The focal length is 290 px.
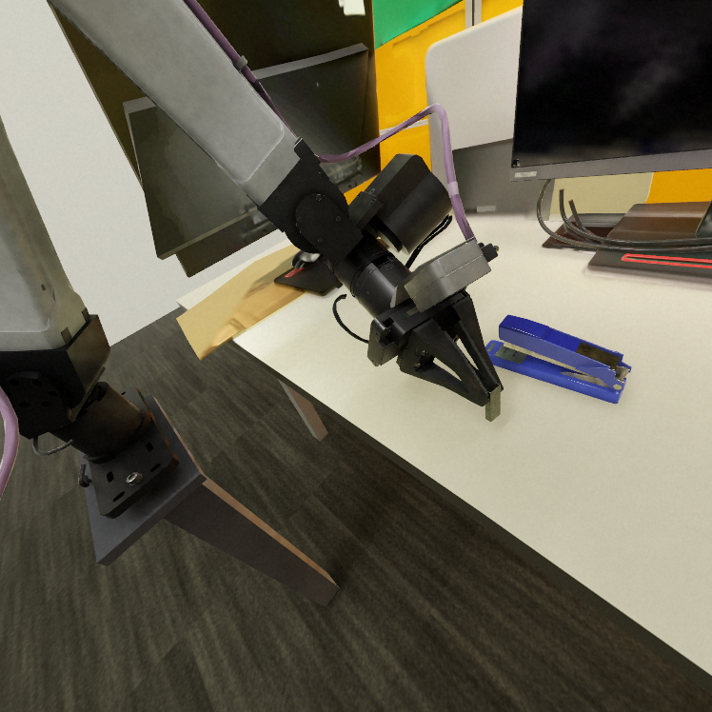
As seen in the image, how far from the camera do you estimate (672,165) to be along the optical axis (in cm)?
31.4

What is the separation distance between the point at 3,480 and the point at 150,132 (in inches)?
15.91

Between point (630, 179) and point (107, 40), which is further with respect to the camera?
point (630, 179)

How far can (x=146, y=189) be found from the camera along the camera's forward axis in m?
0.383

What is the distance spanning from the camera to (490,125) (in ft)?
1.800

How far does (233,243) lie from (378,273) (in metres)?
0.358

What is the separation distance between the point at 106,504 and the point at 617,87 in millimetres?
666

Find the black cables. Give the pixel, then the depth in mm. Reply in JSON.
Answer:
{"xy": [662, 250], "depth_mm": 358}

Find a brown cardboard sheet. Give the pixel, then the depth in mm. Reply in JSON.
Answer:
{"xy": [205, 335], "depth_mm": 553}

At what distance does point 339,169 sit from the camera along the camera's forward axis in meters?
0.593

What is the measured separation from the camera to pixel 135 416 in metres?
0.326

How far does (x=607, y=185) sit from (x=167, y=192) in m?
0.695

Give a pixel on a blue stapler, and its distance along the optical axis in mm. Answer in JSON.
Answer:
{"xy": [532, 351], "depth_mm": 284}

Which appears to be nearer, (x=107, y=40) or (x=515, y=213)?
(x=107, y=40)

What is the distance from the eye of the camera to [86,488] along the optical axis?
0.331 meters

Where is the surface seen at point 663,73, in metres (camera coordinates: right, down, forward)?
(0.306, -0.280, 0.284)

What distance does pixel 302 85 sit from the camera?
0.471 m

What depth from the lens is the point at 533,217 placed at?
0.559 m

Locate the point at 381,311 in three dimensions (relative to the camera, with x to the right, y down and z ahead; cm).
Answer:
(2.4, -4.1, 26.2)

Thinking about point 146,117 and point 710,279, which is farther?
point 146,117
